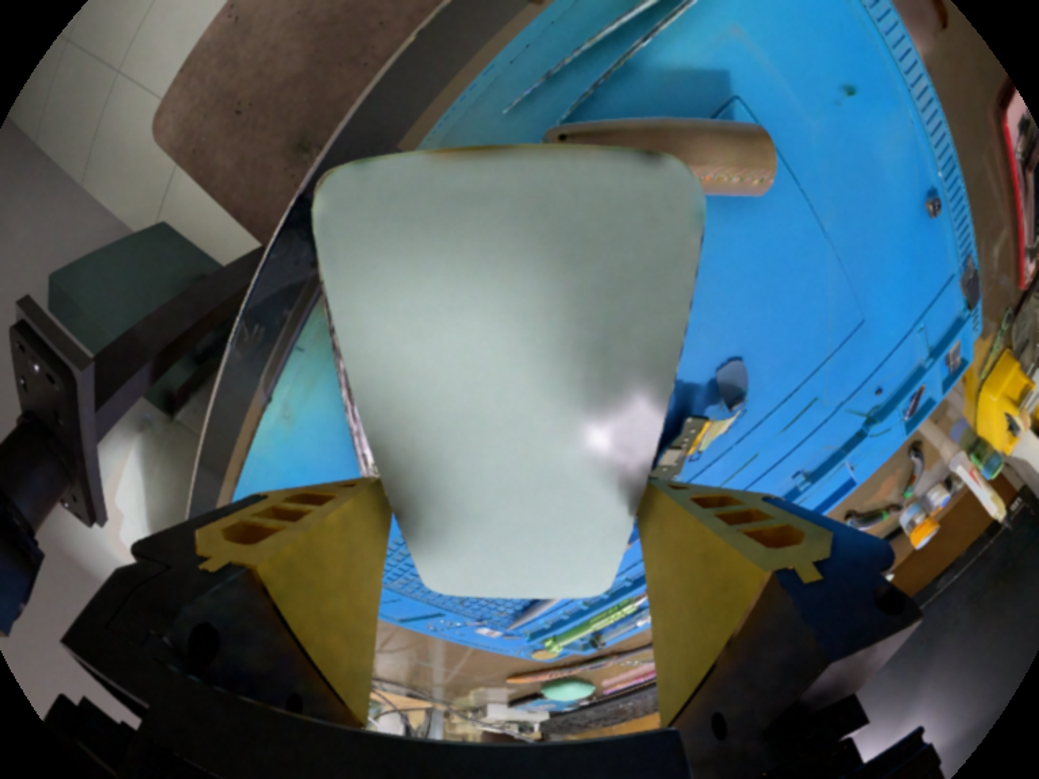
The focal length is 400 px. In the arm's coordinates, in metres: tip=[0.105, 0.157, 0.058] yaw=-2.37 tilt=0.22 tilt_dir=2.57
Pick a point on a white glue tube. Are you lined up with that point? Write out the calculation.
White glue tube: at (963, 469)
Spot straight below the gripper: (508, 402)
Offset right in the image ~ 0.428 m
Offset up in the image ~ -0.095 m
Image right, in the arm's axes = (cos(yaw), sin(yaw)) = (cos(-2.37), sin(-2.37)) = (-0.717, -0.697)
Image up, in the arm's axes = (-sin(yaw), cos(yaw)) = (0.697, -0.717)
Move = offset right * image right + offset up * image up = 0.428 * (-0.717, -0.697) + (-0.095) * (0.697, -0.717) = (-0.373, -0.230) m
Goal = tip + move = (0.105, 0.157) + (-0.373, -0.230) = (-0.268, -0.073) m
Distance to move = sqrt((-0.373)**2 + (-0.230)**2) = 0.438 m
Lined up (within 0.02 m)? 0.438 >= 0.02, so no
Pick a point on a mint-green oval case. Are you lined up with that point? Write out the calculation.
Mint-green oval case: at (559, 694)
Spot straight below the gripper: (508, 402)
Offset right in the image ~ 0.046 m
Offset up in the image ~ -0.390 m
Image right, in the arm's axes = (cos(yaw), sin(yaw)) = (cos(-2.37), sin(-2.37)) = (-0.717, -0.697)
Image up, in the arm's axes = (-sin(yaw), cos(yaw)) = (0.697, -0.717)
Move = offset right * image right + offset up * image up = 0.046 * (-0.717, -0.697) + (-0.390) * (0.697, -0.717) = (-0.305, 0.248) m
Goal = tip + move = (0.105, 0.157) + (-0.305, 0.248) = (-0.200, 0.405) m
Distance to move = sqrt((-0.305)**2 + 0.248**2) = 0.393 m
Lined up (within 0.02 m)? 0.393 >= 0.02, so no
